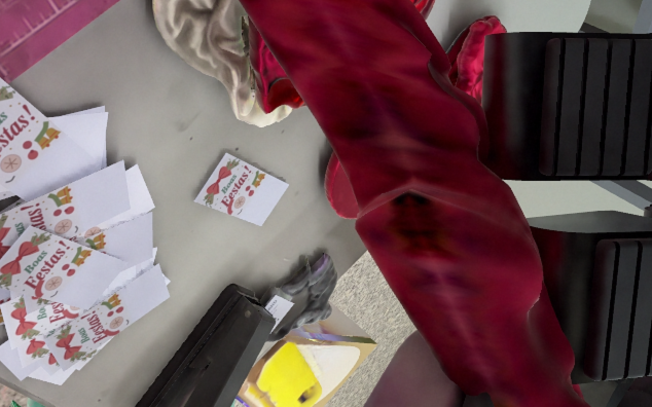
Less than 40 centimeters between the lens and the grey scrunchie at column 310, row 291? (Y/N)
N

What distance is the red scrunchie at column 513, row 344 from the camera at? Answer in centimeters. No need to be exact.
Roughly 8 centimeters

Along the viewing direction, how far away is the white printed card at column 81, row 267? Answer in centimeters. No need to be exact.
Roughly 34 centimeters

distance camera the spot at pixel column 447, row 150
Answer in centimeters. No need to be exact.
Roughly 9 centimeters

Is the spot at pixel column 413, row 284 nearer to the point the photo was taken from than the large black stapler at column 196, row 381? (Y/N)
Y

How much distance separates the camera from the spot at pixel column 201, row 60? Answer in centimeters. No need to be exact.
Roughly 31 centimeters

